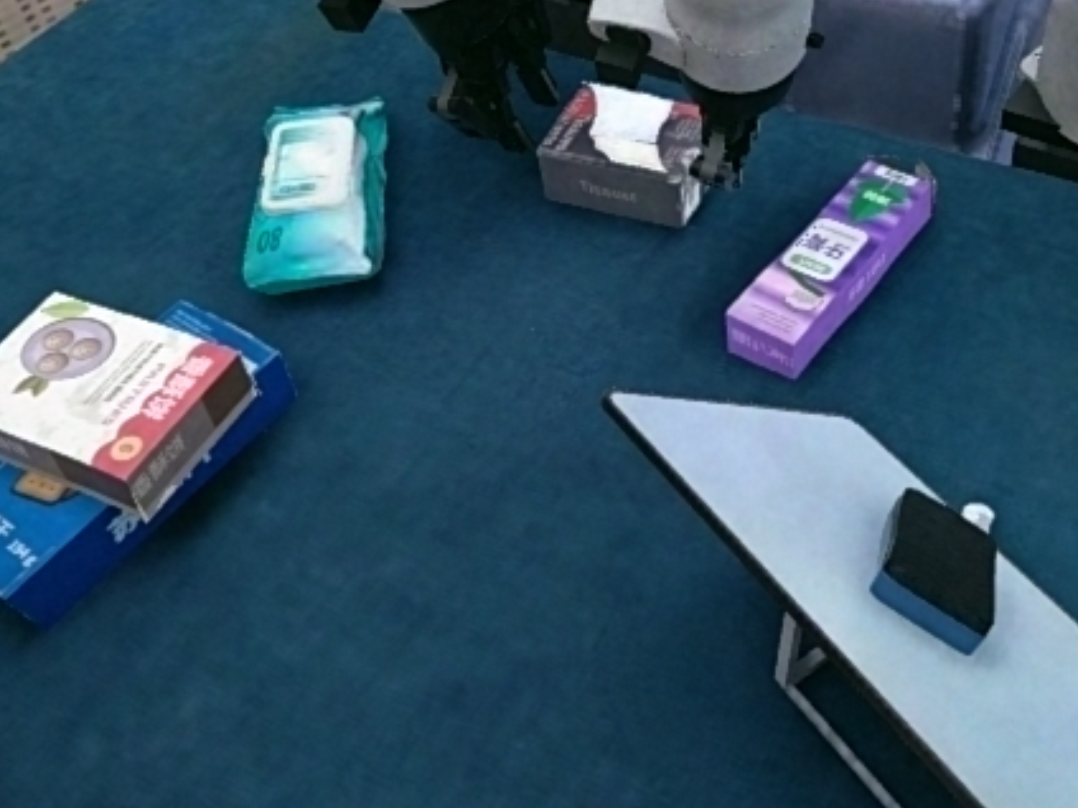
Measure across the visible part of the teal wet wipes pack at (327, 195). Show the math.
Real size ≈ 9.4 cm
Edge pixels: (257, 195), (383, 195)
Apparent size = 383 − 257 = 126 px
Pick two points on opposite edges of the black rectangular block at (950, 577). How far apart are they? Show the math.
Real size ≈ 6.4 cm
Edge pixels: (882, 535), (996, 606)
Apparent size = √((996 − 882)² + (606 − 535)²) = 134 px
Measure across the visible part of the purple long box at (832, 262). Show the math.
Real size ≈ 6.2 cm
Edge pixels: (801, 236), (869, 294)
Apparent size = √((869 − 801)² + (294 − 236)²) = 89 px
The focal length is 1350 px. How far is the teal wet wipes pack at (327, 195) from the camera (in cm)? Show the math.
Depth = focal length × real size / apparent size = 1350 × 9.4 / 126 = 100.7 cm
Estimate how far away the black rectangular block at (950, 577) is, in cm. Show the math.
Depth = focal length × real size / apparent size = 1350 × 6.4 / 134 = 64.5 cm
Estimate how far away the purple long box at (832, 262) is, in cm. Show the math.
Depth = focal length × real size / apparent size = 1350 × 6.2 / 89 = 94.0 cm
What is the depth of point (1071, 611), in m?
0.75
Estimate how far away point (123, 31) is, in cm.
125.0
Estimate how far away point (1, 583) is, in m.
0.76
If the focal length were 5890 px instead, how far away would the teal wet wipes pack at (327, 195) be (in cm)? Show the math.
Depth = focal length × real size / apparent size = 5890 × 9.4 / 126 = 439.4 cm
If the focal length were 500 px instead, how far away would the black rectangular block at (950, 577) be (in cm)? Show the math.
Depth = focal length × real size / apparent size = 500 × 6.4 / 134 = 23.9 cm
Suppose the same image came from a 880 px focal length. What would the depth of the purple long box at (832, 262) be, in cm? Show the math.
Depth = focal length × real size / apparent size = 880 × 6.2 / 89 = 61.3 cm
